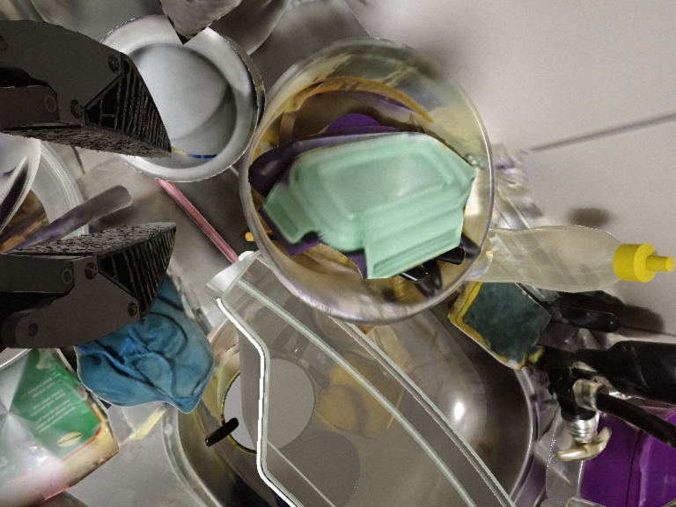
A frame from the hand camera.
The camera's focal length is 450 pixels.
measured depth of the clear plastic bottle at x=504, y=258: 41.2 cm
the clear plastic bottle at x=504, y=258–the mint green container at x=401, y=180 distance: 12.5 cm
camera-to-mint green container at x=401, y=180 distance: 37.6 cm
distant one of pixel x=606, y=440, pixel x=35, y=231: pixel x=606, y=440
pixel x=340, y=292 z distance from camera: 40.6 cm
